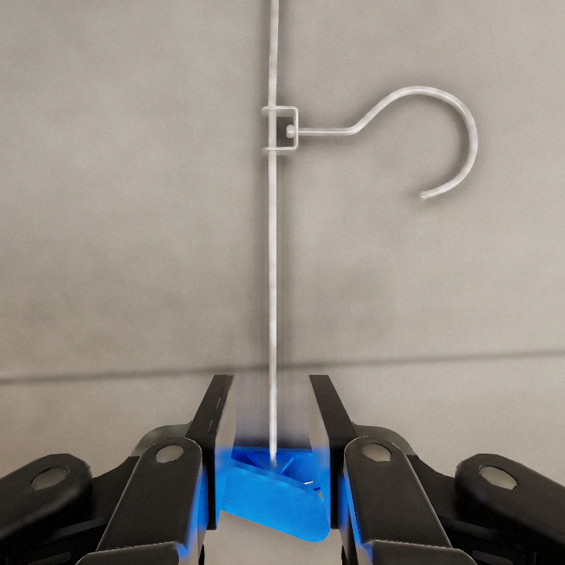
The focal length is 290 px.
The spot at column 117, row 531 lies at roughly 3.9 centimetres from the camera.
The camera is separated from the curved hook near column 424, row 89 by 11.3 centimetres.
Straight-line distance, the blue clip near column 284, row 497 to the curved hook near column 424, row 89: 16.0 centimetres.
